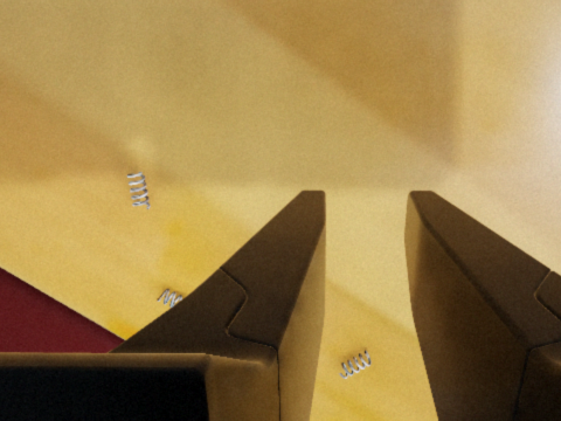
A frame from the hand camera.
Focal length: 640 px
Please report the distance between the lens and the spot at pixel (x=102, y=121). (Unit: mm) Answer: Approximately 170 millimetres.
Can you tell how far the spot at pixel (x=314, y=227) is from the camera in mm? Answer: Approximately 89 millimetres.
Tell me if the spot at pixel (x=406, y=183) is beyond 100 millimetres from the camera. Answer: Yes.
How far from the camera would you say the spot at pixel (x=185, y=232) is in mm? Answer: Approximately 181 millimetres.
